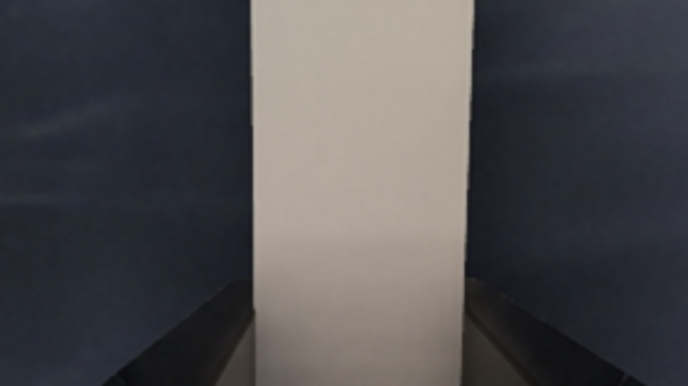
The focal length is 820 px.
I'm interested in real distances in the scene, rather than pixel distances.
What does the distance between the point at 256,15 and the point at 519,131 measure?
0.05 metres

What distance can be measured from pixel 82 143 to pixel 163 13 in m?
0.03

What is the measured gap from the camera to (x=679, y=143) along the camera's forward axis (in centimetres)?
11.9

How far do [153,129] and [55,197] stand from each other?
0.03m

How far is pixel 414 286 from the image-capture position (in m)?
0.10

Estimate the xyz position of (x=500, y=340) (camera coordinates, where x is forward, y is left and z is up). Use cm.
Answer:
(9.2, -1.7, -1.7)

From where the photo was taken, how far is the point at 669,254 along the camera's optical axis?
0.397ft

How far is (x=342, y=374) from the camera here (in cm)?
10.4

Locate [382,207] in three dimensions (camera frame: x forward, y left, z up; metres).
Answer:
(0.101, -0.005, -0.002)

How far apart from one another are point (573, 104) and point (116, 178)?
8.3 centimetres

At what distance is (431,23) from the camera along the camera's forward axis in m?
0.10

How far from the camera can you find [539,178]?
126mm

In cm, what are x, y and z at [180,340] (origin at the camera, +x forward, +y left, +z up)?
(9.1, 1.8, -1.7)

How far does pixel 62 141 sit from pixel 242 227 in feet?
0.14

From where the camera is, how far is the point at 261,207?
10.0 centimetres

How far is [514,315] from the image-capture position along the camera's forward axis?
0.10 meters

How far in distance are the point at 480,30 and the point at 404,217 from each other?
1.56 inches

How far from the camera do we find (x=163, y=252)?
0.15 metres
